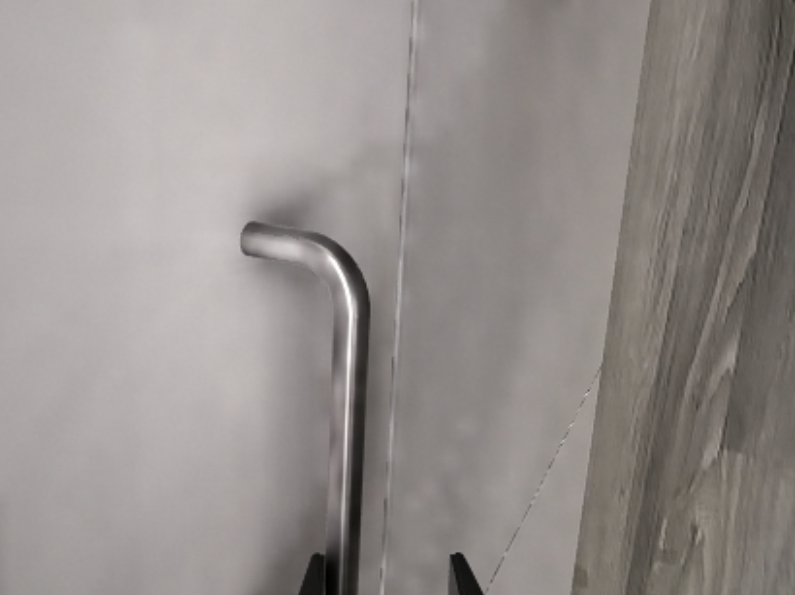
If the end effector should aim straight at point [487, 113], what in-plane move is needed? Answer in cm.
4.7 to the right, then 9.7 up
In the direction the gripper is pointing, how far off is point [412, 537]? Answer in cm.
10.4
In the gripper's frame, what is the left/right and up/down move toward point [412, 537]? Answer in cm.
1.6 to the right, then 6.7 down
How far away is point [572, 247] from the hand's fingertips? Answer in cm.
37.4
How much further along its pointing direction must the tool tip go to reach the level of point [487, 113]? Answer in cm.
14.9
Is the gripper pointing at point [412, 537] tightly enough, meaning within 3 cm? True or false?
false
